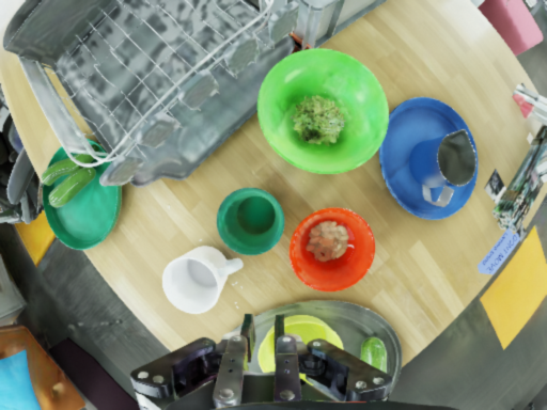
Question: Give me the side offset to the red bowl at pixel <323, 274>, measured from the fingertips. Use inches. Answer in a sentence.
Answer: Relative to the jaws, the side-to-side position of the red bowl at pixel <323, 274> is 3 in right.

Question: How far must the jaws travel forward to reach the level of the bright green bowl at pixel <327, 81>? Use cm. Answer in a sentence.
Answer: The remaining forward travel before the fingers are even with the bright green bowl at pixel <327, 81> is 15 cm.

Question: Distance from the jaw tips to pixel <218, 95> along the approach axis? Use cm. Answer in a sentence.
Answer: Projected onto the approach axis, the distance from the fingertips to pixel <218, 95> comes to 15 cm.

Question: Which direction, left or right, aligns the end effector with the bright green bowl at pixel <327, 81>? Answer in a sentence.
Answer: The side of the gripper that the bright green bowl at pixel <327, 81> is on is the right.

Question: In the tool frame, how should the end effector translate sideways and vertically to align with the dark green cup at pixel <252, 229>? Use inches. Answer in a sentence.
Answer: The in-plane displacement from the gripper axis to the dark green cup at pixel <252, 229> amounts to 1 in left and 2 in up.

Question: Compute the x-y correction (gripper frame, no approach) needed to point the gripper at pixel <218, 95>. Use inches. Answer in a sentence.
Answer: In the tool frame, pointing the fingers straight at pixel <218, 95> calls for a shift of 3 in left and 9 in up.

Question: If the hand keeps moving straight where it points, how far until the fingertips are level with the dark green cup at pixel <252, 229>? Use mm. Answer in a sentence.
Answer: Along the gripper's pointing direction, the dark green cup at pixel <252, 229> lies ahead of the fingertips by 180 mm.

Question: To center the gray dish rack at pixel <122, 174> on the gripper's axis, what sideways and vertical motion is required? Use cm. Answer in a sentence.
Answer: The sideways and vertical offset from the gripper's axis to the gray dish rack at pixel <122, 174> is 16 cm left and 13 cm up.

